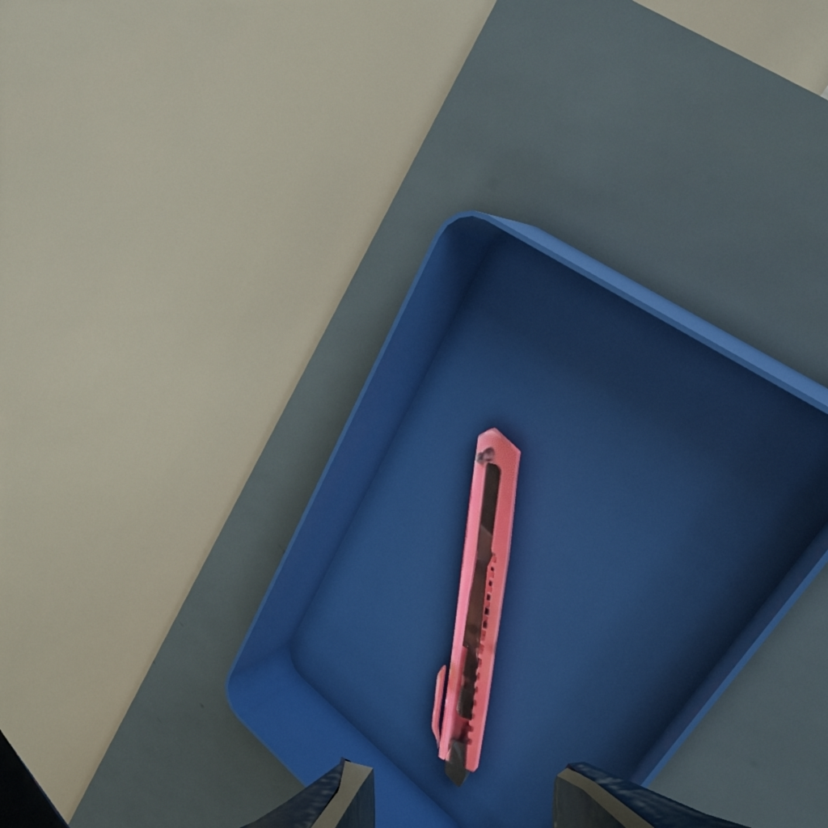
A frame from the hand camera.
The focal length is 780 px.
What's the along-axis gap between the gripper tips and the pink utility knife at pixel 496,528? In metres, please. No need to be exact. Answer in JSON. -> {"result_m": 0.14}
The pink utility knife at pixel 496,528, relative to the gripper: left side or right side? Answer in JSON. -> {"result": "right"}
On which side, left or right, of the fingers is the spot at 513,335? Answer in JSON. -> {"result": "right"}
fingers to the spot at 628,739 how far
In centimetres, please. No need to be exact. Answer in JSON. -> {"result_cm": 16}
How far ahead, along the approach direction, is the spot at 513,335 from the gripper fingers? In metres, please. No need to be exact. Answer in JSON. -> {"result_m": 0.16}
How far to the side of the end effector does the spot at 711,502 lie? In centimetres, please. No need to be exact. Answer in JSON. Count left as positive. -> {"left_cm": -8}
